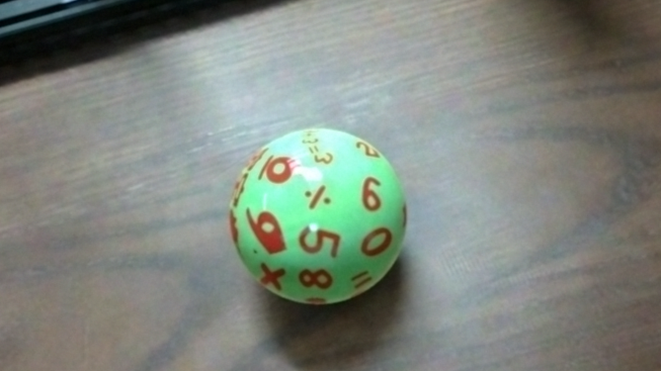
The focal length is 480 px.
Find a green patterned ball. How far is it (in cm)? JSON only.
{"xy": [333, 191], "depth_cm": 15.0}
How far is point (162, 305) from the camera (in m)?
0.205
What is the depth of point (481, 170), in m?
0.223
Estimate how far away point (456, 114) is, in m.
0.238
